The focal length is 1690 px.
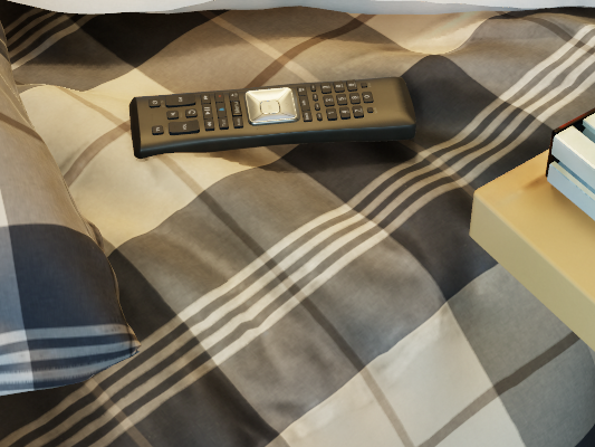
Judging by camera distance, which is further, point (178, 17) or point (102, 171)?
point (178, 17)

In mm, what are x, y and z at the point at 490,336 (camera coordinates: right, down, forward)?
(127, 74, 1115)

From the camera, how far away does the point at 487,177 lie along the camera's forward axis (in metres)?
1.151

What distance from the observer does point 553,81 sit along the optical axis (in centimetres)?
119.0

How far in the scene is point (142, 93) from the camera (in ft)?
3.958

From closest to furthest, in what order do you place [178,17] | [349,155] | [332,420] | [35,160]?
[35,160] < [332,420] < [349,155] < [178,17]

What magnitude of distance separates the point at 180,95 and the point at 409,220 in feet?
0.590

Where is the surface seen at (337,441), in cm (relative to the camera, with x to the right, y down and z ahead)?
(2.5, 13.8, 107.1)

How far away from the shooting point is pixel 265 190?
3.687ft

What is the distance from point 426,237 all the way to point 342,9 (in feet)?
0.741

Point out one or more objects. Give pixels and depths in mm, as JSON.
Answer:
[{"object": "black remote", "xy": [241, 122], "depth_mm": 1137}]

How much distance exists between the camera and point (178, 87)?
121.7cm

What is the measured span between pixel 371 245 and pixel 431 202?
0.052 metres

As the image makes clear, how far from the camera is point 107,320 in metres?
0.956

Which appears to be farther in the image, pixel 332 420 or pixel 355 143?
pixel 355 143

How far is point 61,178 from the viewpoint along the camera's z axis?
1018mm

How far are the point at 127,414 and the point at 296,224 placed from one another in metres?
0.172

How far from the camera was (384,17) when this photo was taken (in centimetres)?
125.1
